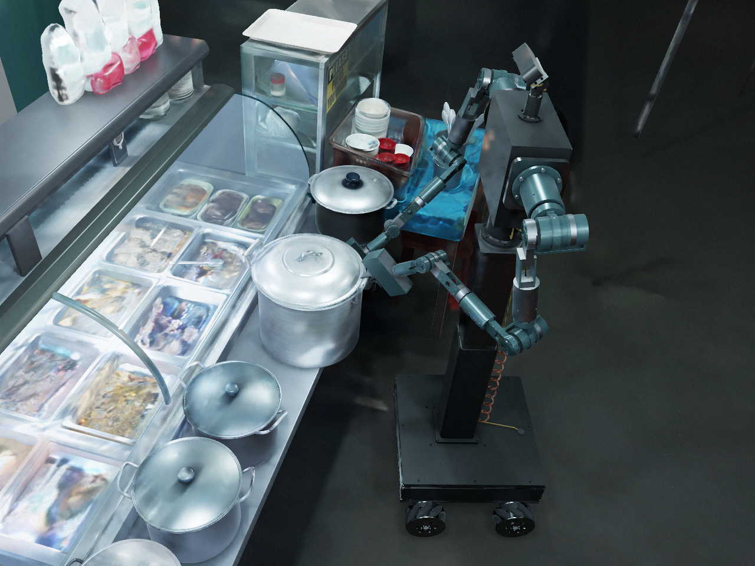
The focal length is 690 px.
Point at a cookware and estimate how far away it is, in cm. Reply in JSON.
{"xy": [209, 404], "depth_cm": 196.3}
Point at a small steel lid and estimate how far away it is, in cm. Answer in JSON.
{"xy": [355, 183], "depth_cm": 279.2}
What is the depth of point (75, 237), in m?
2.020
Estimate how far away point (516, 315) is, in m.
1.825
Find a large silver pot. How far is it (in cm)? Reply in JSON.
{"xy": [319, 340], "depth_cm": 227.3}
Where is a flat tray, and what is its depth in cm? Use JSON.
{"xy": [272, 29], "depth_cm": 282.0}
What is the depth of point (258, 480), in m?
2.040
